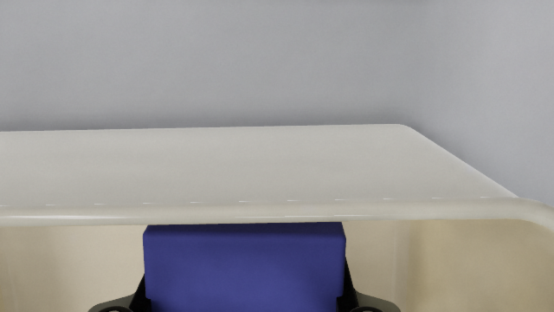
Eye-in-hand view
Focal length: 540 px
the surface at [157, 154] depth value ... 19.3 cm.
depth at the surface at [337, 263] ... 15.8 cm.
closer: the surface at [386, 144] or the surface at [261, 275] ... The surface at [261, 275].
the surface at [378, 128]-the surface at [248, 165] closer to camera ... The surface at [248, 165].
viewer distance to the surface at [333, 133] ... 22.6 cm.
3D distance between the surface at [378, 128] and the surface at [248, 165] ... 8.3 cm.
3D dist the surface at [333, 133] to the surface at [261, 275] ... 8.5 cm.
